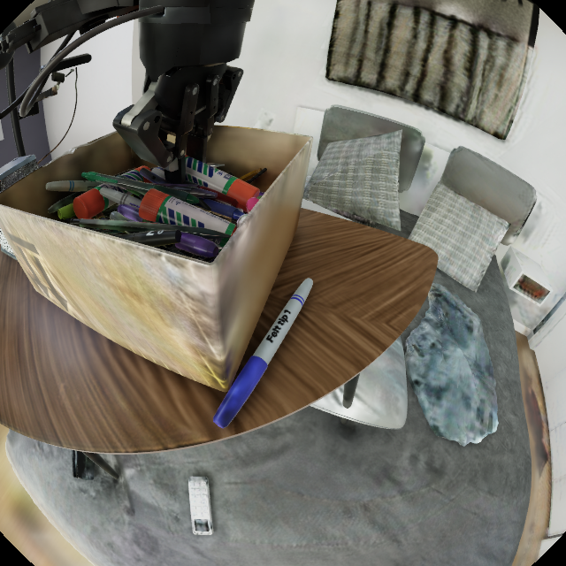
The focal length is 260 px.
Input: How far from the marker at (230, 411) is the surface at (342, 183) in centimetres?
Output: 117.4 centimeters
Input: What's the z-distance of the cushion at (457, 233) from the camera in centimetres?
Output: 104.0 centimeters
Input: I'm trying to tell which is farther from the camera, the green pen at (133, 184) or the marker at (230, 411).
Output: the green pen
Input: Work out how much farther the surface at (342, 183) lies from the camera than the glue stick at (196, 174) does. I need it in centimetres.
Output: 90.6 centimeters
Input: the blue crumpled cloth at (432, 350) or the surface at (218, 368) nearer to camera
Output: the surface at (218, 368)
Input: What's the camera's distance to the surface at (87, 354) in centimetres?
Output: 15.0 centimeters
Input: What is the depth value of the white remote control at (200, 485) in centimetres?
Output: 42.2 centimeters
